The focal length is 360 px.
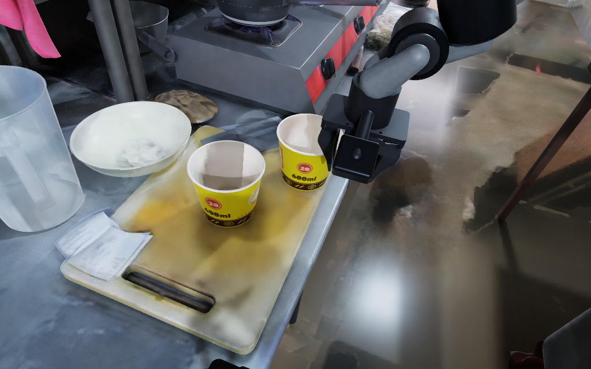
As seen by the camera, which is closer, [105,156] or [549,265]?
[105,156]

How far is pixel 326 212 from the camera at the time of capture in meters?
0.641

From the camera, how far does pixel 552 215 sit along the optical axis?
1858 millimetres

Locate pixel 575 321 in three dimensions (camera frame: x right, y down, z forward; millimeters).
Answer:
(295, 144, 377)

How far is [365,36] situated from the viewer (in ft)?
3.699

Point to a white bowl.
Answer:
(101, 126)

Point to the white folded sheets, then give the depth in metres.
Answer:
[114, 247], 0.524 metres

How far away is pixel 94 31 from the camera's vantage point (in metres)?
1.091

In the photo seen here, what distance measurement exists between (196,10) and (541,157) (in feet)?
4.968

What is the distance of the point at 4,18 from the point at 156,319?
0.415m

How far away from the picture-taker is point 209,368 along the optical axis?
26.4cm

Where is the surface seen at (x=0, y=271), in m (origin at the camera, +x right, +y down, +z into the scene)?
(-0.417, 0.123, 0.507)

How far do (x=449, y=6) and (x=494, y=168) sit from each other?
2.051m

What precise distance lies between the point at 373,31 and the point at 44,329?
110.2 centimetres

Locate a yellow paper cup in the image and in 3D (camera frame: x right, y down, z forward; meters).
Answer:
(221, 195), at (-0.104, 0.016, 0.505)

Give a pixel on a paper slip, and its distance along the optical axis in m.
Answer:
(82, 232), 0.534 m

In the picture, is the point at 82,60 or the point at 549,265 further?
the point at 549,265

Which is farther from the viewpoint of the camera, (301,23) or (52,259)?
(301,23)

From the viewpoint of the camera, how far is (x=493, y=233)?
1734 millimetres

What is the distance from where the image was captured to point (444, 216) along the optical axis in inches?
70.27

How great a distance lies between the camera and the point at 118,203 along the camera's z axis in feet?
2.006
